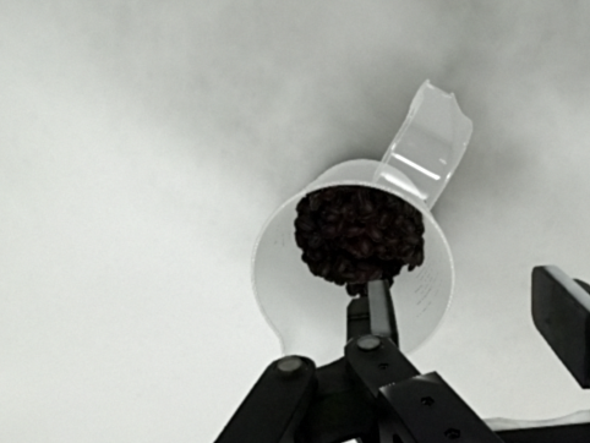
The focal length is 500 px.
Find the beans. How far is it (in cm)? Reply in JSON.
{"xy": [333, 263], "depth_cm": 25.7}
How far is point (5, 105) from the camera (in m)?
0.28
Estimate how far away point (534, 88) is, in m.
0.26
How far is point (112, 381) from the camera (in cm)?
33.1
